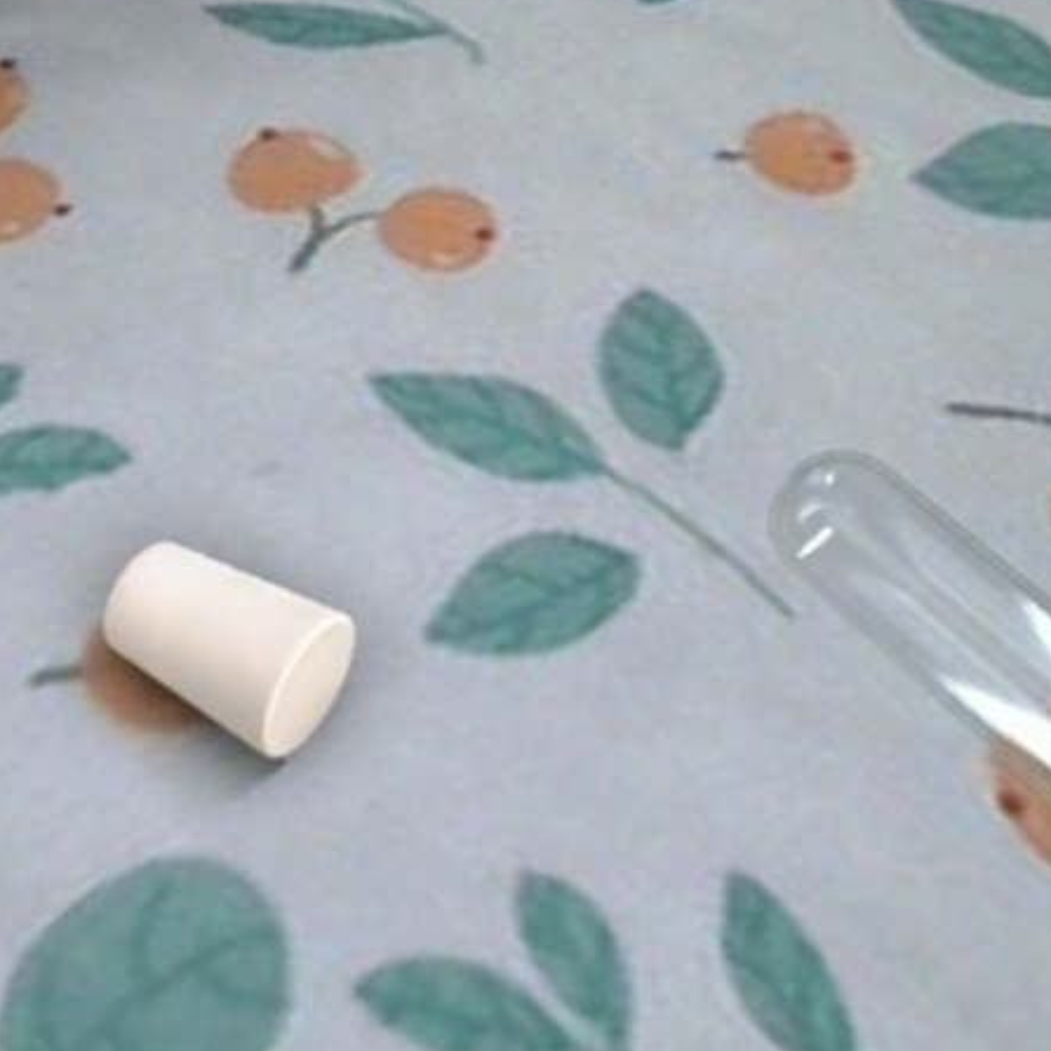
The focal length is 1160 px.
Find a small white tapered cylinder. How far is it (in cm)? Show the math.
Location: (215, 645)
Edges: (127, 566), (331, 702)
Span in the image = √((331 − 127)² + (702 − 566)²) = 245 px
Real span ≈ 3.1 cm
Distance from the camera = focal length × real span / span in the image = 1160 × 3.1 / 245 = 14.7 cm
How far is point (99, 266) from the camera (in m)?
0.20
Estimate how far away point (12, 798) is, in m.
0.15
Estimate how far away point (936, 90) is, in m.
0.24
